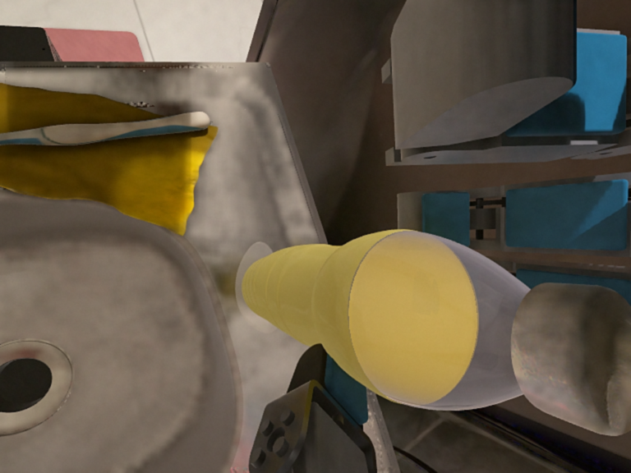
(1) I'm checking: the yellow detergent bottle near (450, 328) further than 40 millimeters from the camera?
(A) No
(B) Yes
Solution: (B)
(2) Looking at this photo, is the spot at pixel (334, 125) farther from the camera than the spot at pixel (544, 145)?
(A) No
(B) Yes
Solution: (B)
(3) farther from camera: the spot at pixel (160, 447) or the spot at pixel (20, 138)?
(A) the spot at pixel (20, 138)
(B) the spot at pixel (160, 447)
Solution: (B)
(4) Which has the larger depth value, the spot at pixel (179, 357) or the spot at pixel (121, 128)?
(A) the spot at pixel (179, 357)
(B) the spot at pixel (121, 128)
Solution: (A)
(5) Range to the spot at pixel (133, 181)?
(A) 471 millimeters
(B) 247 millimeters
(C) 898 millimeters
(D) 130 millimeters
Solution: (B)
(6) What is the Euclidean distance between the spot at pixel (121, 128) and the yellow detergent bottle near (450, 328)?
(A) 771 millimeters
(B) 469 millimeters
(C) 1267 millimeters
(D) 286 millimeters
Solution: (D)
